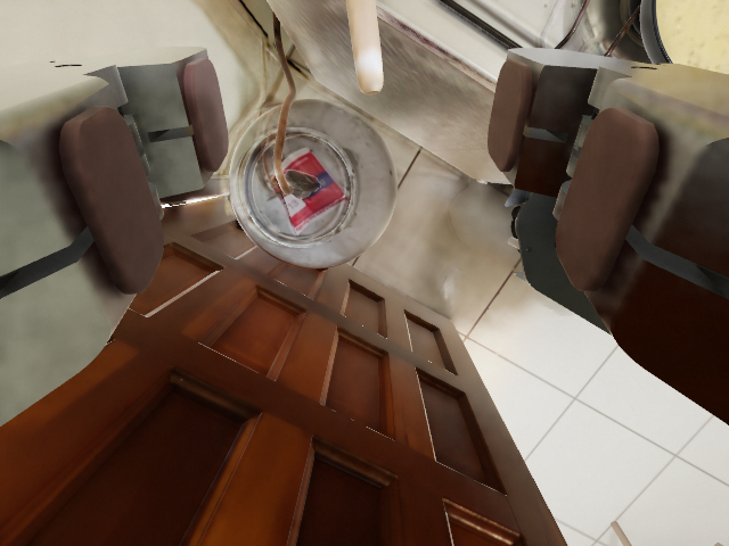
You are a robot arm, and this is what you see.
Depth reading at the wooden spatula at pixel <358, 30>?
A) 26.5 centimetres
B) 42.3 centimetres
A
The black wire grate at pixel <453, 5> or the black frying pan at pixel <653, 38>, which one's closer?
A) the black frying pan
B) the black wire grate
A
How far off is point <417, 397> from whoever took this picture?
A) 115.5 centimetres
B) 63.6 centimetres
B
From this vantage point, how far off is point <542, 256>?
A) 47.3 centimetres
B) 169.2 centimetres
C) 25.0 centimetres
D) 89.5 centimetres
D
